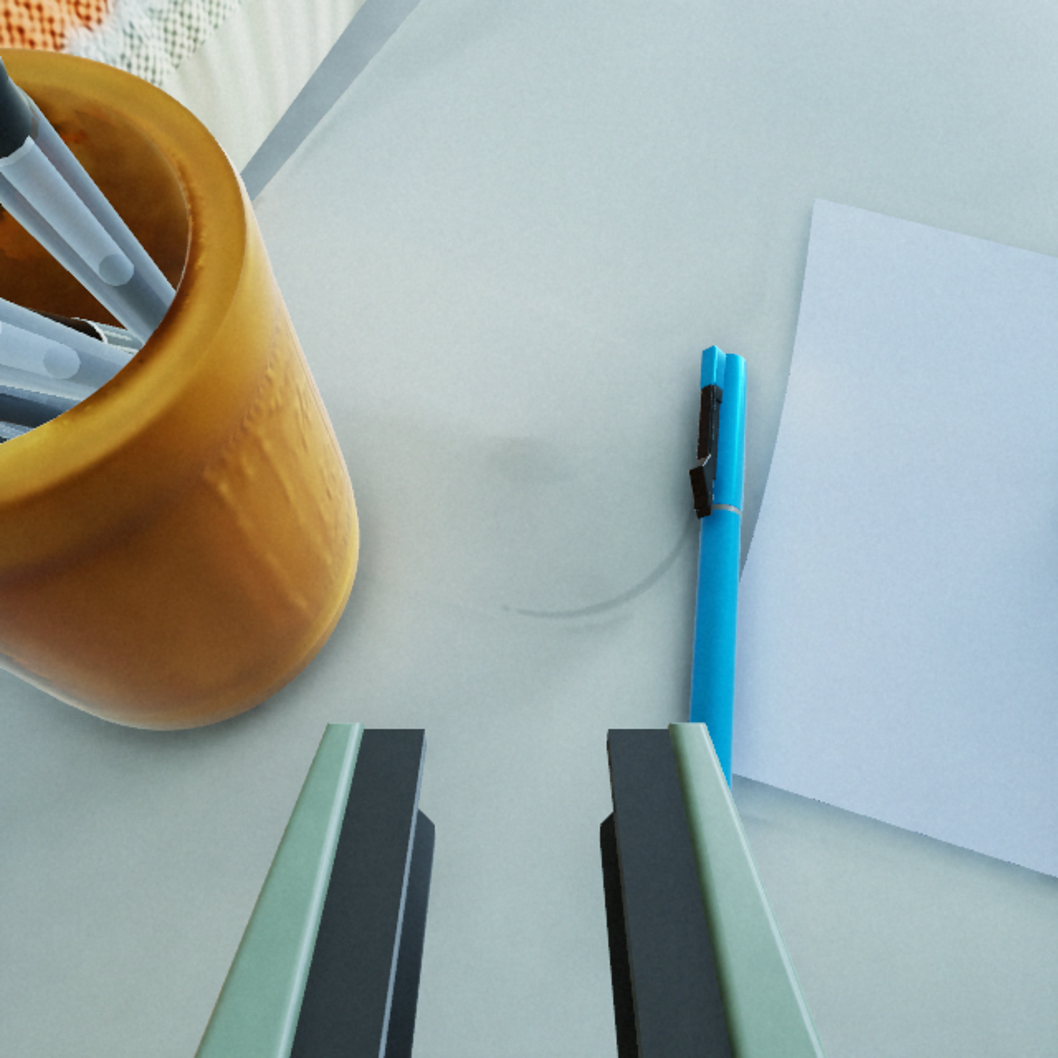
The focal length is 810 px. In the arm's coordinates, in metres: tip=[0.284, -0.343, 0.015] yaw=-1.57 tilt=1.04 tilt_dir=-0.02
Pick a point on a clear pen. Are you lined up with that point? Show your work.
Clear pen: pixel (66, 228)
Spot straight below the gripper: (507, 856)
Offset right in the image: about -0.054 m
Offset up in the image: about 0.056 m
Image right, in the arm's axes = (cos(yaw), sin(yaw)) = (cos(-1.57), sin(-1.57)) = (0.001, -1.000)
Image up, in the arm's axes = (-sin(yaw), cos(yaw)) = (1.000, 0.001)
Move = offset right * image right + offset up * image up = -0.054 * (0.001, -1.000) + 0.056 * (1.000, 0.001) = (0.056, 0.054) m
Goal = tip + move = (0.284, -0.343) + (0.056, 0.054) = (0.340, -0.289) m
Length of the move = sqrt(0.056^2 + 0.054^2) = 0.078 m
Lined up (within 0.02 m)? 0.078 >= 0.02, so no
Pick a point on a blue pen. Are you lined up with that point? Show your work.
Blue pen: pixel (713, 660)
Spot straight below the gripper: (507, 856)
Offset right in the image: about 0.051 m
Offset up in the image: about 0.045 m
Image right, in the arm's axes = (cos(yaw), sin(yaw)) = (cos(-1.57), sin(-1.57)) = (0.001, -1.000)
Image up, in the arm's axes = (-sin(yaw), cos(yaw)) = (1.000, 0.001)
Move = offset right * image right + offset up * image up = 0.051 * (0.001, -1.000) + 0.045 * (1.000, 0.001) = (0.045, -0.051) m
Goal = tip + move = (0.284, -0.343) + (0.045, -0.051) = (0.329, -0.394) m
Length of the move = sqrt(0.045^2 + (-0.051)^2) = 0.068 m
Lined up (within 0.02 m)? 0.068 >= 0.02, so no
